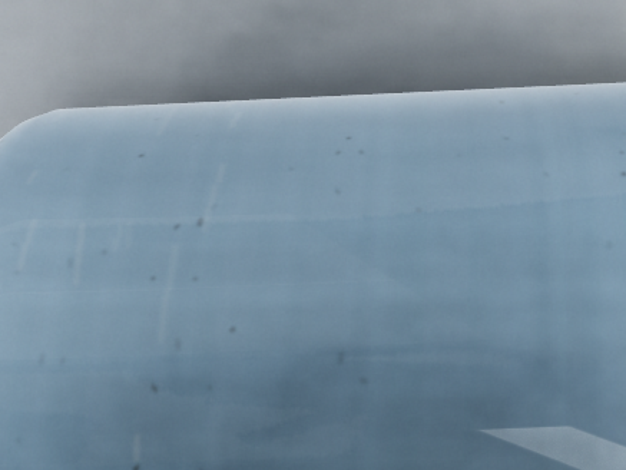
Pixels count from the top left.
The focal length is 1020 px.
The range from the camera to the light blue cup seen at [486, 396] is 3.2 inches.
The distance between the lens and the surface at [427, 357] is 3.3 inches.
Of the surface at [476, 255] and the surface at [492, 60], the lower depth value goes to the surface at [476, 255].
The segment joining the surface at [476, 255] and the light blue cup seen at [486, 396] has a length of 0.5 inches.
